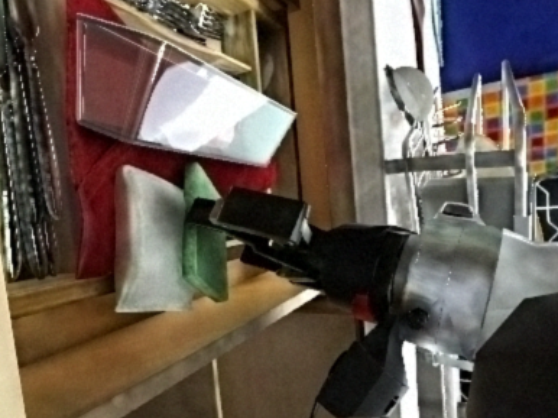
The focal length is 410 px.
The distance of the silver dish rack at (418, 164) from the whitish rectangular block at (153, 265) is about 262 millimetres.
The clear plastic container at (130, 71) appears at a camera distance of 245 millimetres.
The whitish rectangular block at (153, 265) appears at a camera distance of 287 millimetres.
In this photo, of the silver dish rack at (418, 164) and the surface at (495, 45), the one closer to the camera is the silver dish rack at (418, 164).
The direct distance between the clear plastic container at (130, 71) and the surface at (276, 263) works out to 201 millimetres.
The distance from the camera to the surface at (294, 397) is 493 millimetres.
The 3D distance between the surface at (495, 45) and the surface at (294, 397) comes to 835 millimetres.
